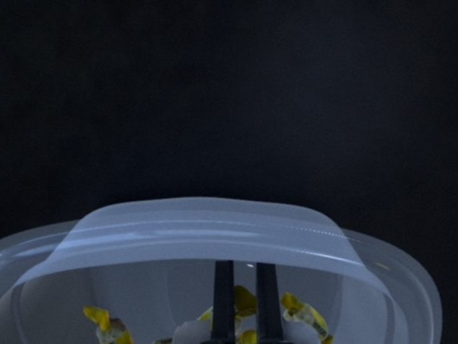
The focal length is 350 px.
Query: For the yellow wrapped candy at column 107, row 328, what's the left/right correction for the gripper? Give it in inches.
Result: Left 2.8 inches.
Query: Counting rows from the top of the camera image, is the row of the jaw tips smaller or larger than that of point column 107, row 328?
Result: Smaller.
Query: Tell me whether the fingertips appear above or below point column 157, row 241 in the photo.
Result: Below.
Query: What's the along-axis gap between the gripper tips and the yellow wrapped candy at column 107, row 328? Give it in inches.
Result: 0.6 inches.
